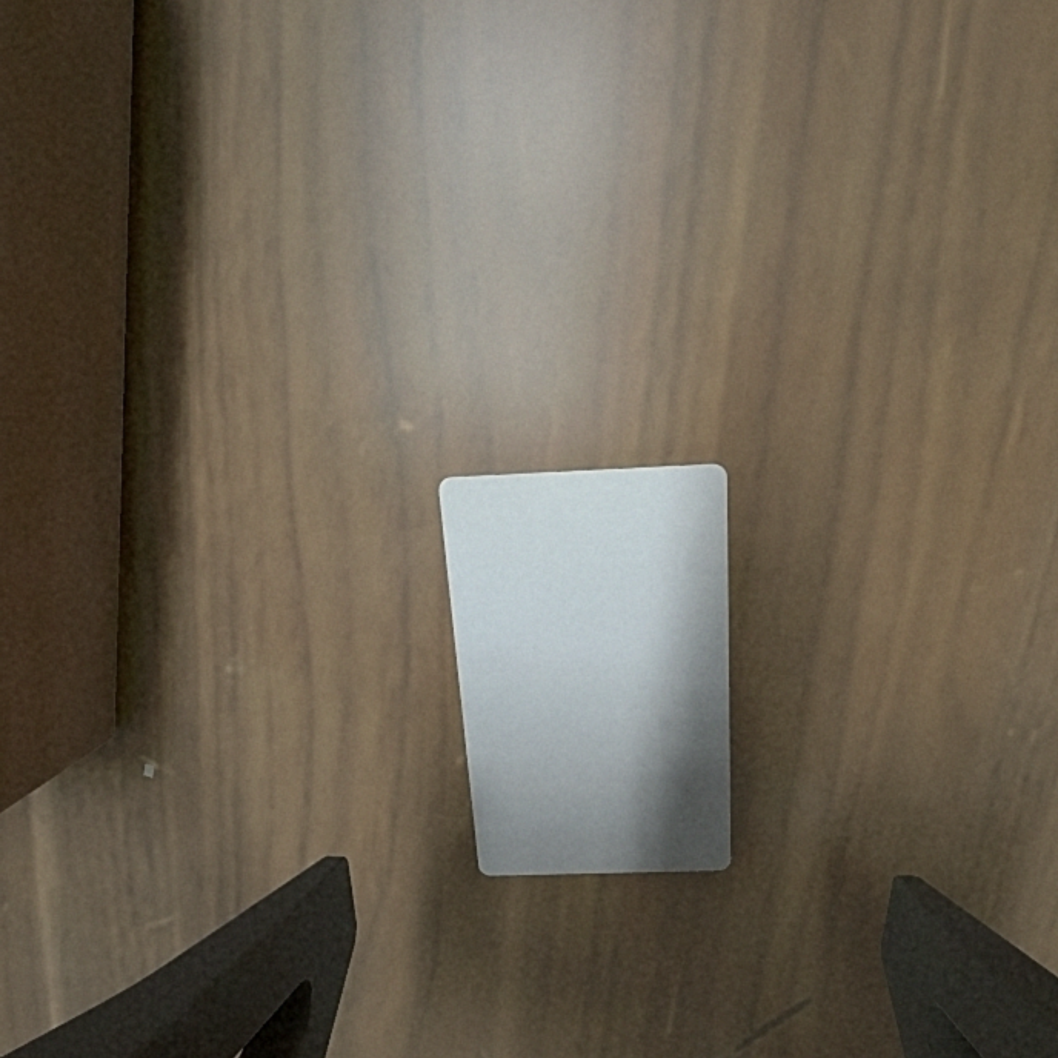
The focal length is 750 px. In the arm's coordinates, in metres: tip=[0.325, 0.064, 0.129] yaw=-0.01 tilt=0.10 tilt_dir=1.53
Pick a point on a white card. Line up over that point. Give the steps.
White card: pixel (585, 677)
Where the gripper would land: (617, 724)
Gap right in the picture ≈ -0.006 m
Gap up in the picture ≈ 0.010 m
Picture right, in the arm's axes = (cos(yaw), sin(yaw)) = (cos(-0.01), sin(-0.01)) = (1.000, -0.010)
Picture up, in the arm's axes = (-sin(yaw), cos(yaw)) = (0.010, 1.000)
Move = gap right × picture right + gap up × picture up = -0.006 × (1.000, -0.010) + 0.010 × (0.010, 1.000) = (-0.006, 0.010) m
Goal = tip + move = (0.325, 0.064) + (-0.006, 0.010) = (0.319, 0.074) m
Length of the move = √((-0.006)² + 0.010²) = 0.012 m
Already lined up (within 0.02 m)? 0.012 < 0.02, so yes
